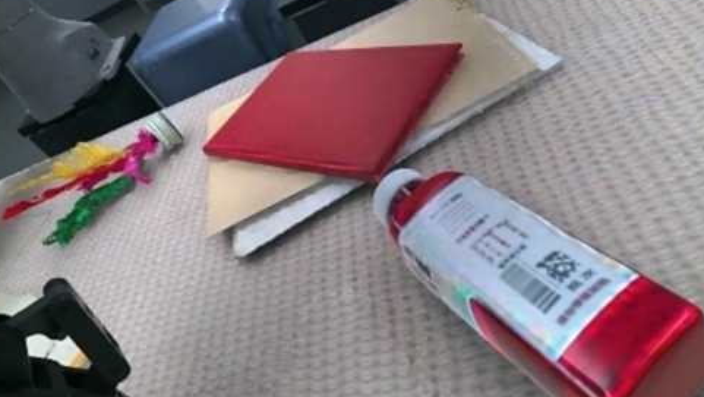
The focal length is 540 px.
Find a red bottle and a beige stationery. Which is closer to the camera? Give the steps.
Red bottle: at (479, 246), depth ~ 26.2 cm
Beige stationery: at (442, 16), depth ~ 54.3 cm
Comparison: 26.2 < 54.3
Closer: red bottle
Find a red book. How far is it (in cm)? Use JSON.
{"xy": [328, 91], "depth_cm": 50.3}
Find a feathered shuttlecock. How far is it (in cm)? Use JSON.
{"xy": [81, 207], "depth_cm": 58.4}
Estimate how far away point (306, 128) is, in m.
0.475
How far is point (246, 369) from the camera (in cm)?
35.3
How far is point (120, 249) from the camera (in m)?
0.523
